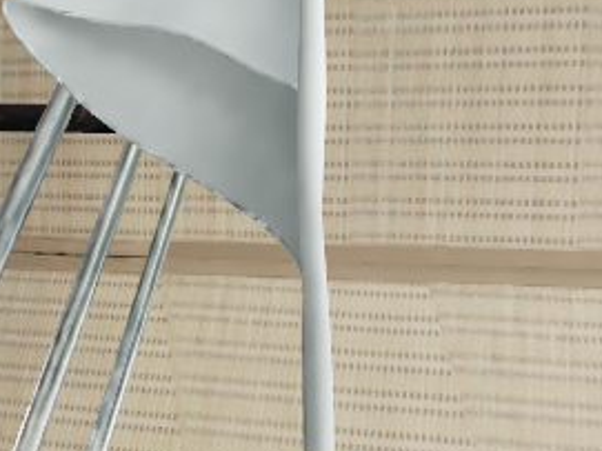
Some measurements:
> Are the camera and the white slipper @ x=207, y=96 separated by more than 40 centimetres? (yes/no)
no
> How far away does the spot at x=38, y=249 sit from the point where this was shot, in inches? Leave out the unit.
45.6
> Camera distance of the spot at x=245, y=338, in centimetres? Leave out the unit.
101.2
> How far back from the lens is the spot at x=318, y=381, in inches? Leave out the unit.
3.9
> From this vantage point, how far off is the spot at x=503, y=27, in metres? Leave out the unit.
0.995
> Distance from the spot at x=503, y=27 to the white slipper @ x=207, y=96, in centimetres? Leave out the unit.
89.3
